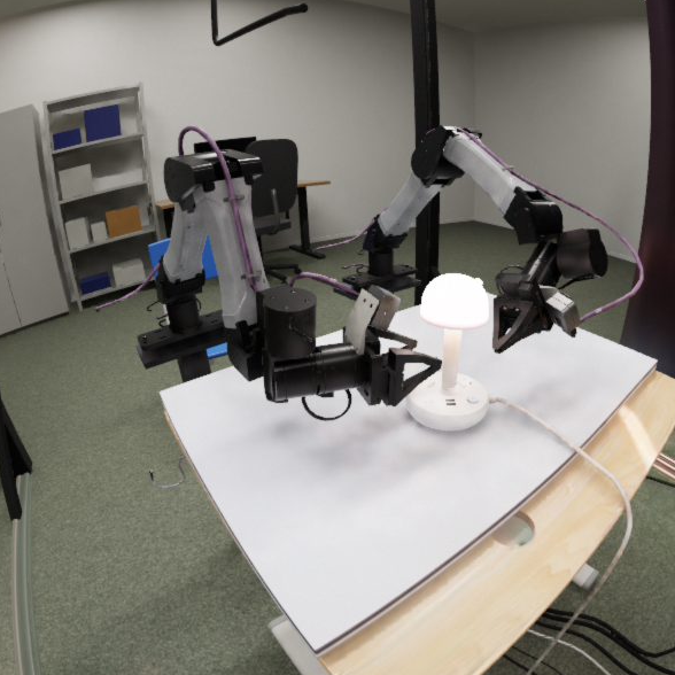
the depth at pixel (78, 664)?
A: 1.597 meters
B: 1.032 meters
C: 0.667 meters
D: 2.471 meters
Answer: C
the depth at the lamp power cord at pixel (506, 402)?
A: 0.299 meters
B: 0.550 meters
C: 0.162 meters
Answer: B
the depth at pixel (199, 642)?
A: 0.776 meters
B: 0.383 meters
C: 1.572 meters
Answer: A
